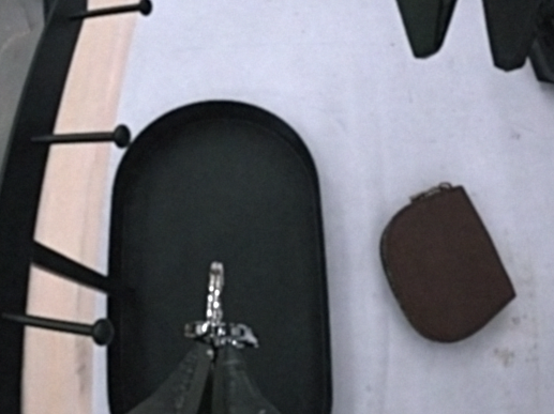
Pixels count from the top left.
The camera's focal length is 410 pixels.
Operator: How far do I shift left or right to line up with the brown leather wallet at (437, 228)? Tell me briefly.
Robot: Something like 156 millimeters to the right.
Operator: Determine how far the end effector tips are from the black stand at (265, 183). Tell me briefly.
Robot: 220 millimeters away.
Operator: Along the approach vector, what's the offset from the TCP to the brown leather wallet at (437, 228)? Tell me briefly.
Robot: 143 millimeters along the approach axis.
